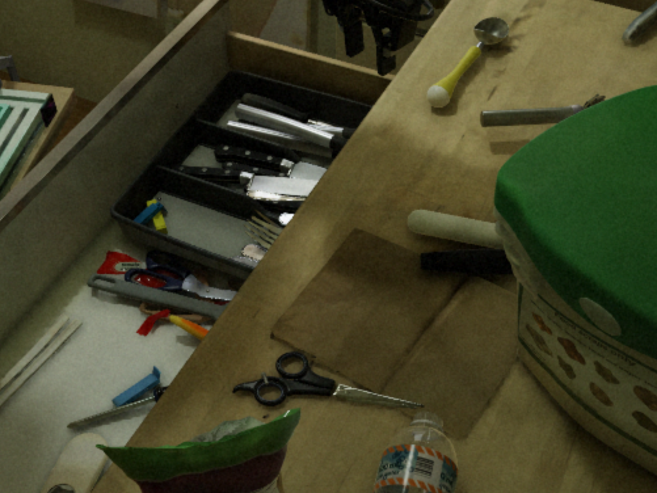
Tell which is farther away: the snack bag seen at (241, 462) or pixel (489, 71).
pixel (489, 71)
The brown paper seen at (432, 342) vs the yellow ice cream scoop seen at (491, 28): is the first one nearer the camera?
yes
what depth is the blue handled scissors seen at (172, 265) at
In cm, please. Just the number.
119.3
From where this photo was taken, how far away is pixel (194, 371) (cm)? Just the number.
86.8
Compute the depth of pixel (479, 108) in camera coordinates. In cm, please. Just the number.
110.9
